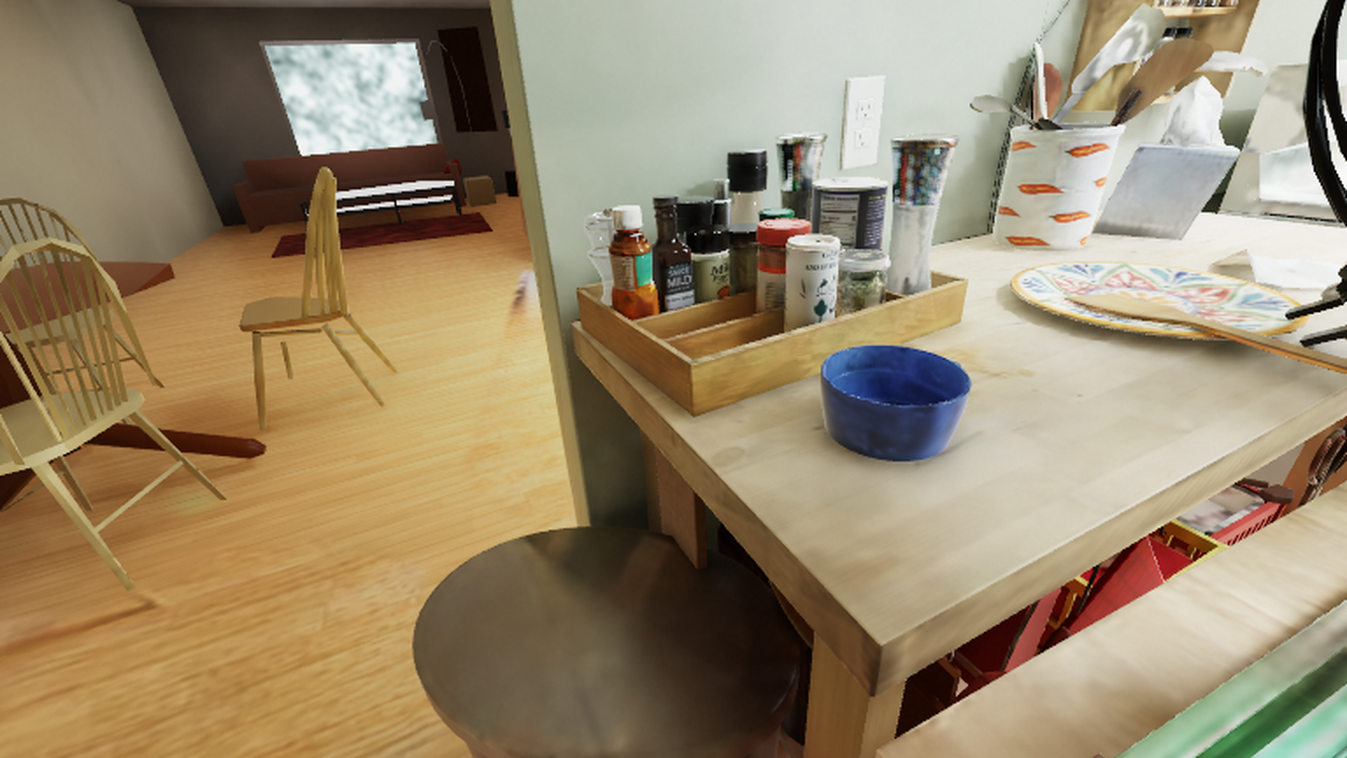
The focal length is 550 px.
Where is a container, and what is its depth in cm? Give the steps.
Pixel: (814, 288)
Endpoints: (786, 283), (836, 284)
Size in pixels = sqrt((836 - 786)**2 + (284 - 283)**2) = 50 px
True size ~ 4.7 cm
Distance from the camera = focal length * true size / size in pixels = 550 * 4.7 / 50 = 51.7 cm
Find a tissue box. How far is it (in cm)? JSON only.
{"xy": [1163, 202], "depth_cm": 87.5}
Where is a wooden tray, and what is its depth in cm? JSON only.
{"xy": [693, 350], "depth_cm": 53.3}
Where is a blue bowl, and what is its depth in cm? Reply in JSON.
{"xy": [912, 416], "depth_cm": 38.1}
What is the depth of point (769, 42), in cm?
68.5
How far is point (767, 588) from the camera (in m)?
0.676
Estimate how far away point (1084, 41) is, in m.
0.906
